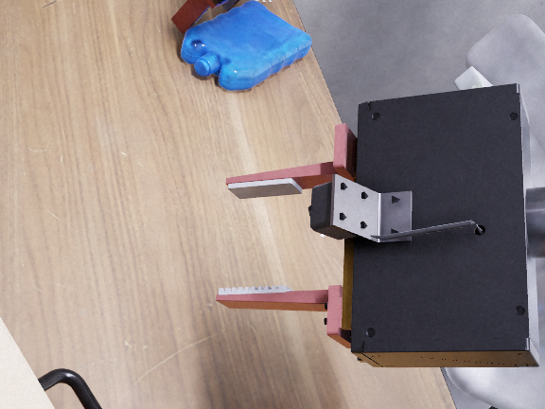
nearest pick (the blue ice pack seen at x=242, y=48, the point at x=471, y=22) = blue ice pack seen at x=242, y=48
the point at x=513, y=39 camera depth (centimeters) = 111
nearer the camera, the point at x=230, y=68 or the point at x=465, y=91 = point at x=465, y=91
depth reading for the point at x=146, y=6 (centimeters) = 90
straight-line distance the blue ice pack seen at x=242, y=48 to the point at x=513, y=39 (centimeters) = 43
